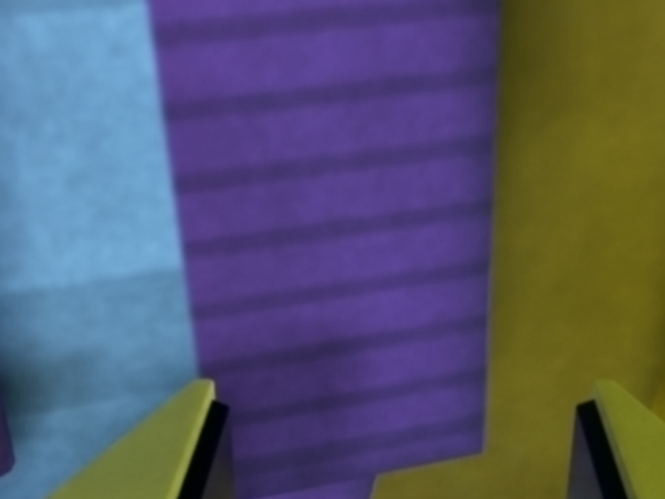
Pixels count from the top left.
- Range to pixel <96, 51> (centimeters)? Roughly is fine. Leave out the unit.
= 8
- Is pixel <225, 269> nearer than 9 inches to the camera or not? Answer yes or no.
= yes
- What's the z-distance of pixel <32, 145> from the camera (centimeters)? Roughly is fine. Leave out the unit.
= 8
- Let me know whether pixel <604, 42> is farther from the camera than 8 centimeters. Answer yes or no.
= yes
